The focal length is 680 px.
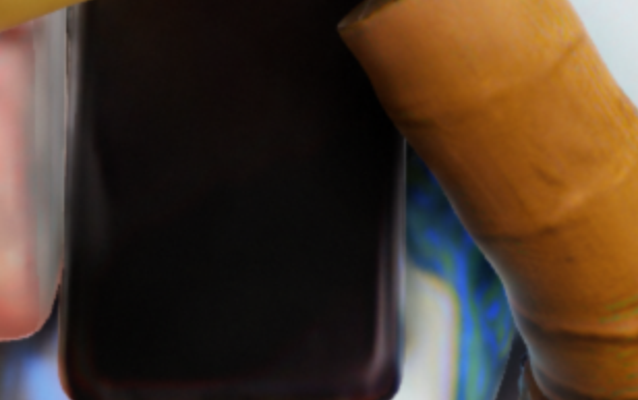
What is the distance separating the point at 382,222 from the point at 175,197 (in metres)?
0.05

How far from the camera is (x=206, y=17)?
0.518 ft

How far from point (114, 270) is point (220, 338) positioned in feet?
0.10

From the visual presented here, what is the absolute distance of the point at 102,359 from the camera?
6.15 inches

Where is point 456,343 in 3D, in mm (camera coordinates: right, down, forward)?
(34, 35, 177)

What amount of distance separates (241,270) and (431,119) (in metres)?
0.06

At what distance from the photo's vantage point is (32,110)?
11.9cm

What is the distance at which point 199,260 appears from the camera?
159 mm

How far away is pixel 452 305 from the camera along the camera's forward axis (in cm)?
17.7

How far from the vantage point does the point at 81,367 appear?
0.510ft

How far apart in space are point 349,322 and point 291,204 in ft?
0.10

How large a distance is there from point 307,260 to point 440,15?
71 mm

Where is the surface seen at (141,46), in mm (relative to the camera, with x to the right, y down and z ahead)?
(-42, -37, 156)

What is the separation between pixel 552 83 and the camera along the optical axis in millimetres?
118

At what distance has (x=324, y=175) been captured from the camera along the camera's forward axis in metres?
0.16

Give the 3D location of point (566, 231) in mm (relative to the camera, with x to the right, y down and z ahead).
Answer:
(43, 5, 126)

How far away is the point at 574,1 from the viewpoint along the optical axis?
0.18 metres

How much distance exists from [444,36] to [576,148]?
0.099ft
